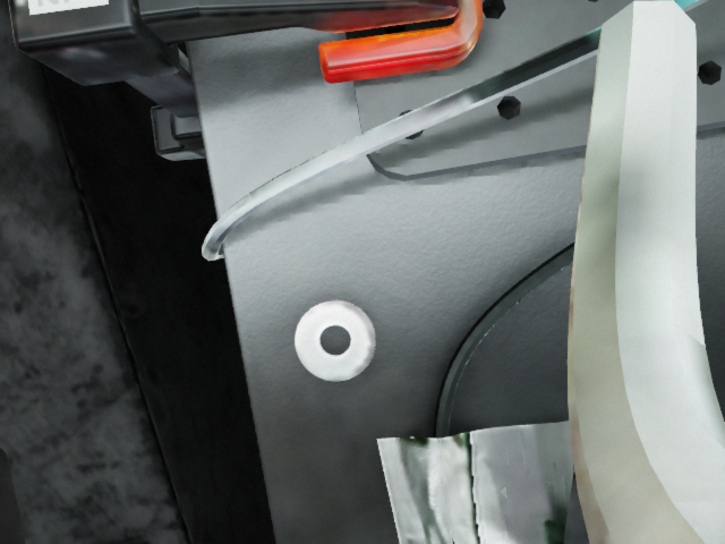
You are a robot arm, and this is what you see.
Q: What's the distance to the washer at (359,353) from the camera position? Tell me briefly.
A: The camera is separated from the washer at (359,353) by 16.2cm.
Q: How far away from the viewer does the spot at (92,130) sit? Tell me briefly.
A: The depth at the spot at (92,130) is 20.9cm.
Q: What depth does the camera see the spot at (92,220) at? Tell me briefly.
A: The camera is separated from the spot at (92,220) by 18.9cm.
